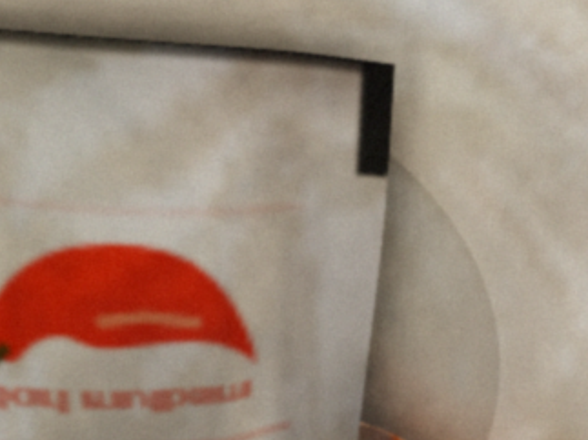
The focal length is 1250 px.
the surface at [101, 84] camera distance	81 millimetres
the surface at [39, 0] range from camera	86 millimetres
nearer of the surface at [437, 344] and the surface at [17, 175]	the surface at [17, 175]
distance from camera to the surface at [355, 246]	89 millimetres
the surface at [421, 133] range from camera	93 millimetres
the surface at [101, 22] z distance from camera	88 millimetres
